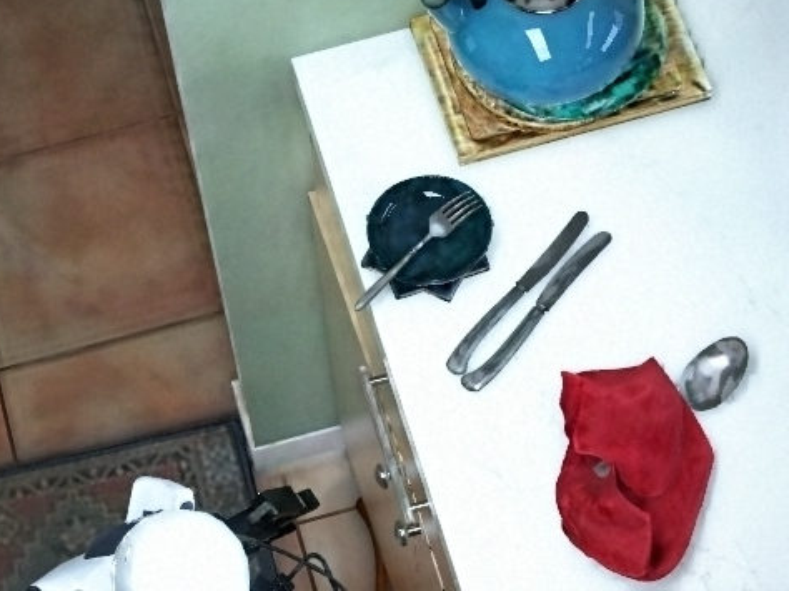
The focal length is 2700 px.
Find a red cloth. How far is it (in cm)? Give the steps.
Location: (664, 476)
Edge pixels: (561, 465), (710, 471)
Apparent size = √((710 − 561)² + (471 − 465)²) = 149 px
Real size ≈ 14.3 cm
Distance from the camera = focal length × real size ÷ apparent size = 2700 × 14.3 ÷ 149 = 259.1 cm
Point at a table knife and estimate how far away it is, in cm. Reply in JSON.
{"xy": [568, 270], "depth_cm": 276.2}
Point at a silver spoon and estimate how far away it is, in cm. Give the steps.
Location: (721, 357)
Edge pixels: (686, 402), (745, 343)
Apparent size = √((745 − 686)² + (402 − 343)²) = 83 px
Real size ≈ 8.3 cm
Distance from the camera = focal length × real size ÷ apparent size = 2700 × 8.3 ÷ 83 = 270.0 cm
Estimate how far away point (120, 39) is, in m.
4.12
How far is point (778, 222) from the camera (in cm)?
277.7
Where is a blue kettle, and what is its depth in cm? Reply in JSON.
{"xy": [576, 67], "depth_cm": 274.2}
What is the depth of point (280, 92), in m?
2.99
